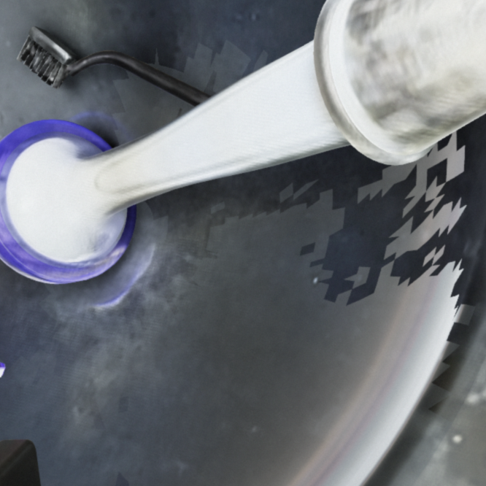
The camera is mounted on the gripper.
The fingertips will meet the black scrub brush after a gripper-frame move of 13.6 centimetres left, 5.5 centimetres up and 37.8 centimetres forward.
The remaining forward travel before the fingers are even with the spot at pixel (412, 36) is 12.9 centimetres.
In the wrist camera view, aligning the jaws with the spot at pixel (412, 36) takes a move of 3.0 centimetres right and 6.0 centimetres up.
